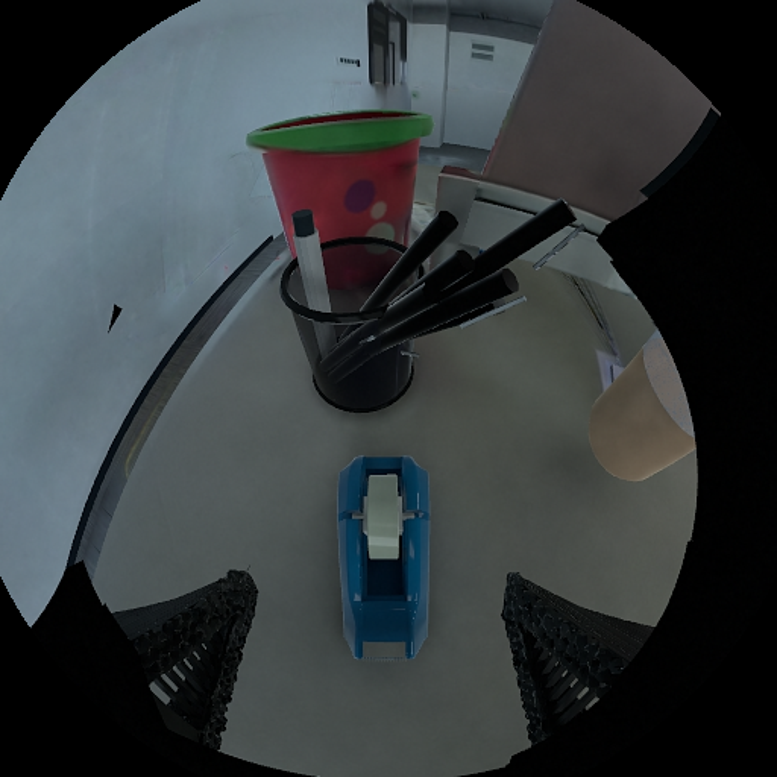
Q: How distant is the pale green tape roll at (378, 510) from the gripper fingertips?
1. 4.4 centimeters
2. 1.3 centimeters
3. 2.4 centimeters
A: 1. 4.4 centimeters
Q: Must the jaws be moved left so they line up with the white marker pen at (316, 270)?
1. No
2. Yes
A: 2. Yes
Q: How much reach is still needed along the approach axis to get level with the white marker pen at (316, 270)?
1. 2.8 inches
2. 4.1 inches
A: 2. 4.1 inches
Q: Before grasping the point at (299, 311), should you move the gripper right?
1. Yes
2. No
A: 2. No
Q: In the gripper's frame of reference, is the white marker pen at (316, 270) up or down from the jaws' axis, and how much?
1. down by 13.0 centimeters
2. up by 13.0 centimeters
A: 2. up by 13.0 centimeters
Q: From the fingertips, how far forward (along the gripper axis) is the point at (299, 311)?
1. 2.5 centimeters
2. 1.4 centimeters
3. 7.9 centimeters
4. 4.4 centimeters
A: 3. 7.9 centimeters
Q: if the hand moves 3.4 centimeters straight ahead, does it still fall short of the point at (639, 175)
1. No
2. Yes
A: 2. Yes
